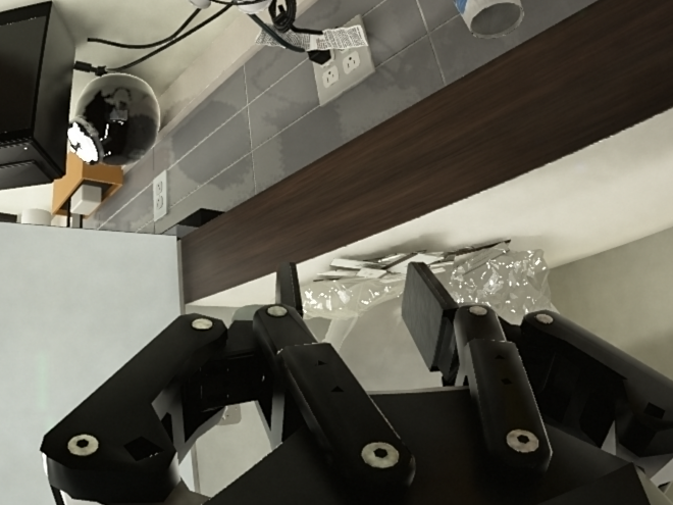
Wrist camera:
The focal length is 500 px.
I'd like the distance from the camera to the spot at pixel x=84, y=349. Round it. 32 cm
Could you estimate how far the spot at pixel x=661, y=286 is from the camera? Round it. 41 cm
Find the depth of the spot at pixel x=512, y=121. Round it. 21 cm
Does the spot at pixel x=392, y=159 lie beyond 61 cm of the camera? no
